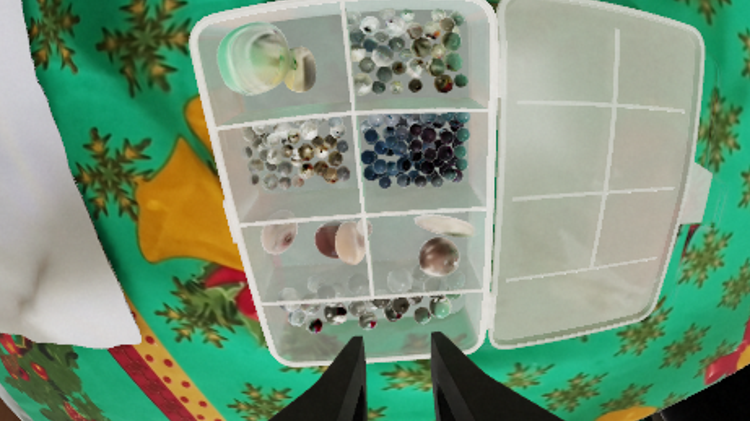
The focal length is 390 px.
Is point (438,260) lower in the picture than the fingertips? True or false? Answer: false
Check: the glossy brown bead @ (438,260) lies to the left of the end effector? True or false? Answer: false
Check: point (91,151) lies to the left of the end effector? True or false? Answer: true
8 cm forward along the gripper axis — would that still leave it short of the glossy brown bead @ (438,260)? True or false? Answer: false
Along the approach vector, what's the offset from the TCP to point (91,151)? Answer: 2.0 in
